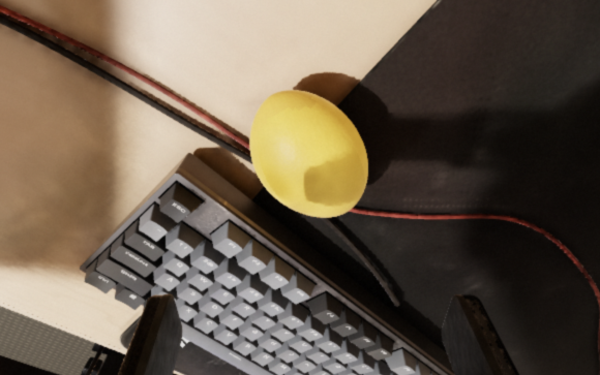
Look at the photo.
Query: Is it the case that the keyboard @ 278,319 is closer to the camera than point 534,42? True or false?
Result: false
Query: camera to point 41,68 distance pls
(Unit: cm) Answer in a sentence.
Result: I'd estimate 19.2 cm.
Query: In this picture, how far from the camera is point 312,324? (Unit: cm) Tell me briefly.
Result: 25.6 cm, roughly.
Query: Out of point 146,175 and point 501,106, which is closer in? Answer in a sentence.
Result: That would be point 501,106.
